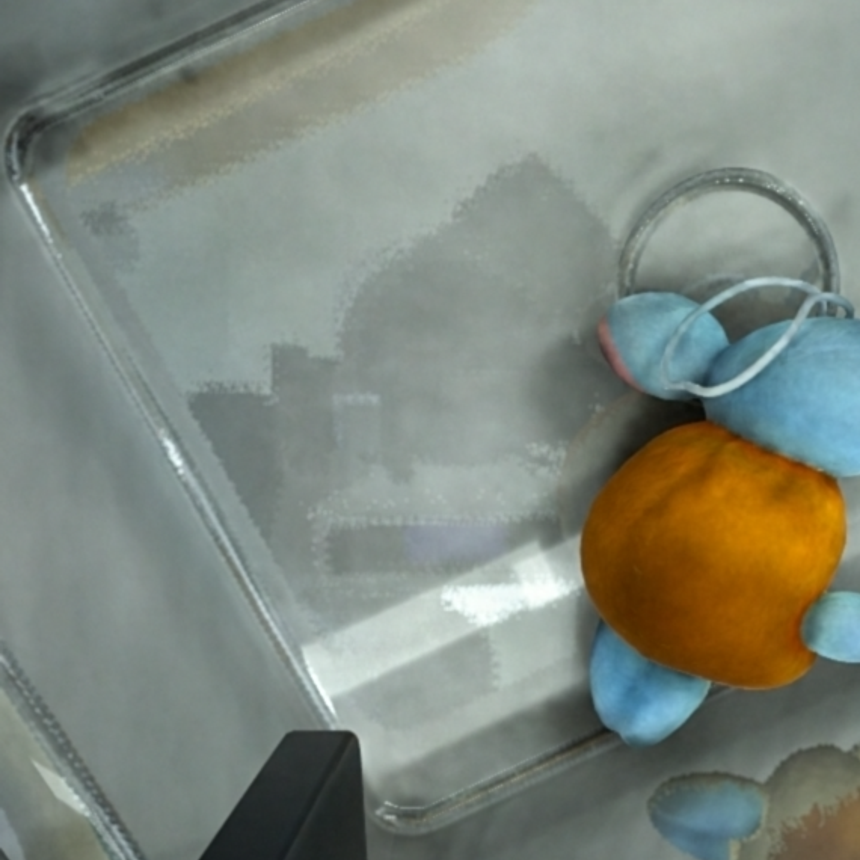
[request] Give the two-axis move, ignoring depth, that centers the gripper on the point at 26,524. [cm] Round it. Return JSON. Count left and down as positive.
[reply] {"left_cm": 9, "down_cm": -2}
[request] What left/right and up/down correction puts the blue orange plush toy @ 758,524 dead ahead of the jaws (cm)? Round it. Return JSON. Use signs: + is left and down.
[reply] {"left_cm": -2, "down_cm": -2}
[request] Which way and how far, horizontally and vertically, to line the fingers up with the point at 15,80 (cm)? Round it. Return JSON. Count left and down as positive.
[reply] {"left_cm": 10, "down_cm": -8}
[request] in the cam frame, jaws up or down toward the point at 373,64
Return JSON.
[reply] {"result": "up"}
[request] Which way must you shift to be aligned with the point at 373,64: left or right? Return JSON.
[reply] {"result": "left"}
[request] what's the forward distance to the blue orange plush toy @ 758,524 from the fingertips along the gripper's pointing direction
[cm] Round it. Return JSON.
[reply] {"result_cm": 7}
